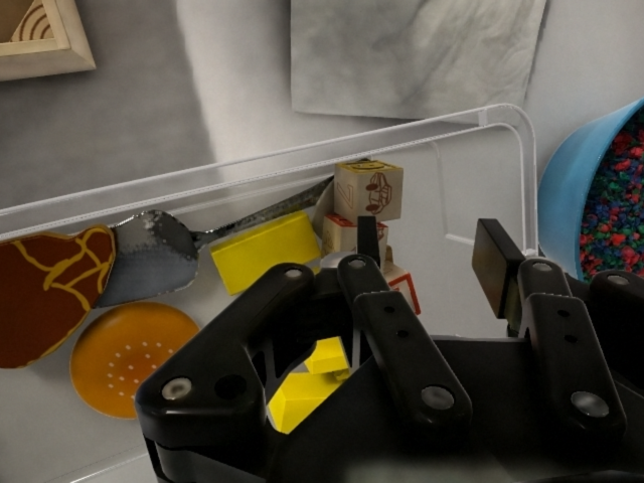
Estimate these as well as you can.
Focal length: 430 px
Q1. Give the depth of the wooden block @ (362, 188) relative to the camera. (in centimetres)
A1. 23.3

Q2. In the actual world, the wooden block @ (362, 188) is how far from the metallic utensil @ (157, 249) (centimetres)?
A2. 11.7

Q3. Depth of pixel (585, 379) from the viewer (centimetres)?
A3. 7.6

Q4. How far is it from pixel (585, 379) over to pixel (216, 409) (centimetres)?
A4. 6.7

